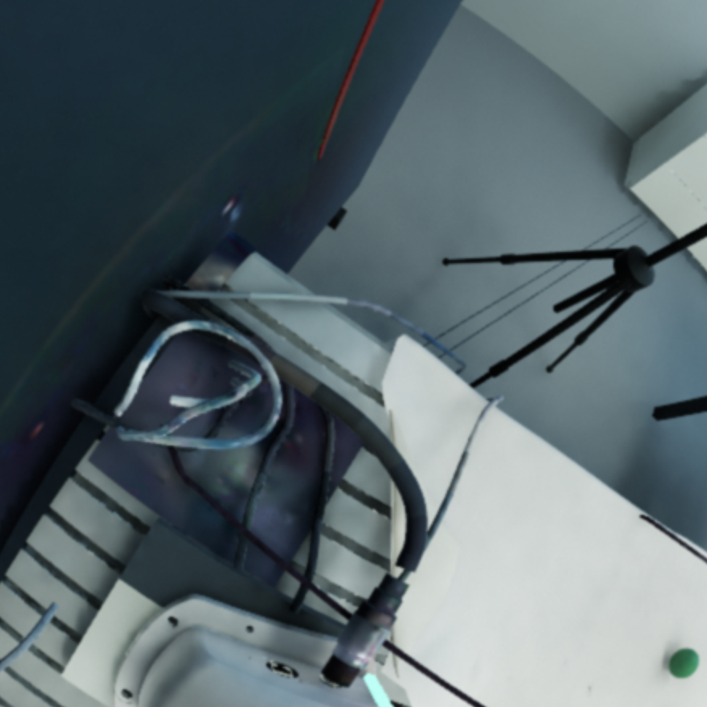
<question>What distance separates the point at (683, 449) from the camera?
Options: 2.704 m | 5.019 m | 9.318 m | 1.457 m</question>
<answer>1.457 m</answer>
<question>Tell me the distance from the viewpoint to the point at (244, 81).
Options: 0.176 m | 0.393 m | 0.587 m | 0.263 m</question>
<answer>0.263 m</answer>
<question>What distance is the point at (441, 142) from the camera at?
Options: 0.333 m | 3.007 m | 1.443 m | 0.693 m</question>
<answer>1.443 m</answer>
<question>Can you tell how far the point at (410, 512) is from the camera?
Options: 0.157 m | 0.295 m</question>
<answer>0.295 m</answer>
